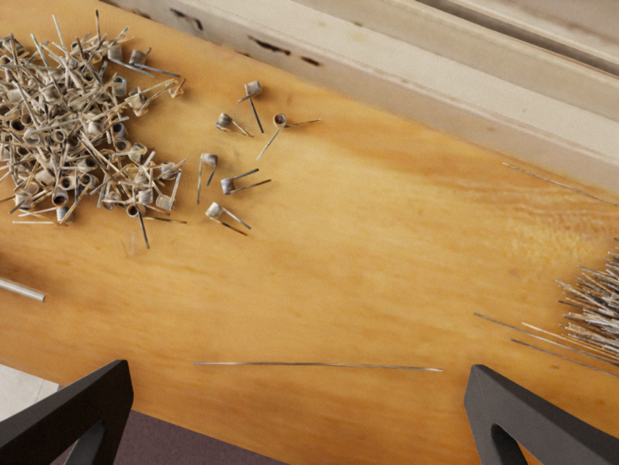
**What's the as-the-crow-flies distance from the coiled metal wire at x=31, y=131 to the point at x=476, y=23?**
Just about 128 millimetres.

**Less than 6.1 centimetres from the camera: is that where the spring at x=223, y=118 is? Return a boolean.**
False

